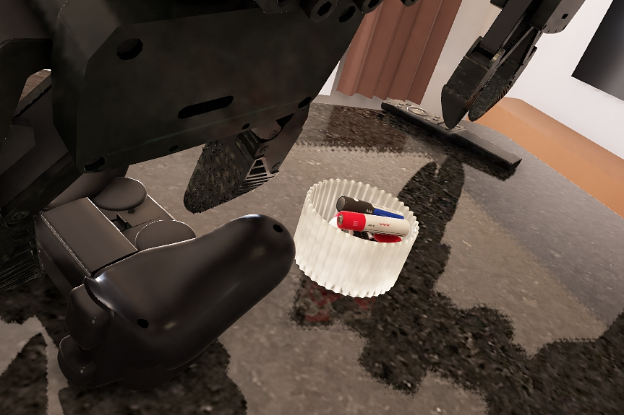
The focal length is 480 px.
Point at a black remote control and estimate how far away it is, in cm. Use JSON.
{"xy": [471, 146], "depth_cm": 51.3}
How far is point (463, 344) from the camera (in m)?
0.263
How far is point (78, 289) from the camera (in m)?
0.176
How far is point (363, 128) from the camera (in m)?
0.513
